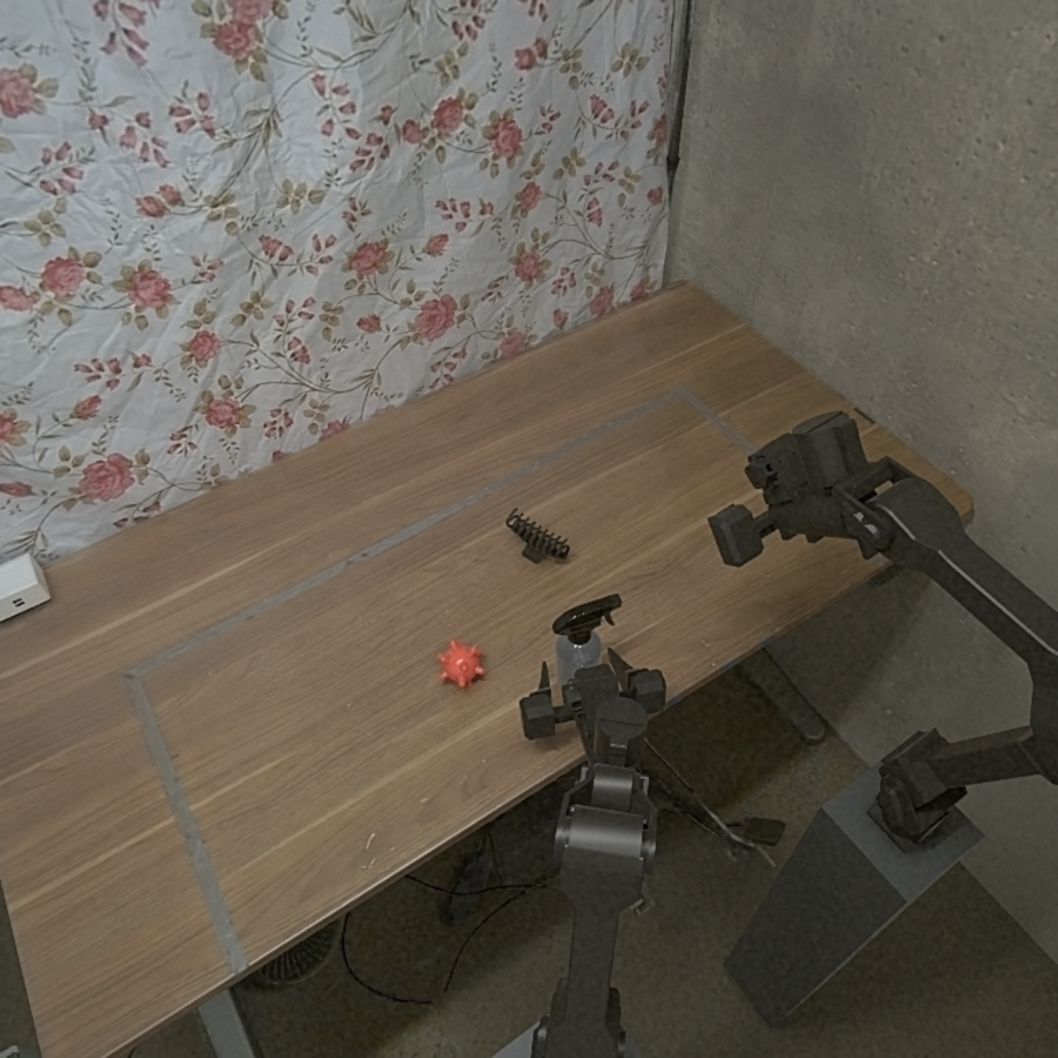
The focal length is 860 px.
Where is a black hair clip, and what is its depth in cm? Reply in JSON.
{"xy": [535, 548], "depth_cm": 134.7}
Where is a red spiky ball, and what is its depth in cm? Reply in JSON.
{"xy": [463, 668], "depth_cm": 117.5}
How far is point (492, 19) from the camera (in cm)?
123.6
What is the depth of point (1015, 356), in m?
1.239
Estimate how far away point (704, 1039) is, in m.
1.694
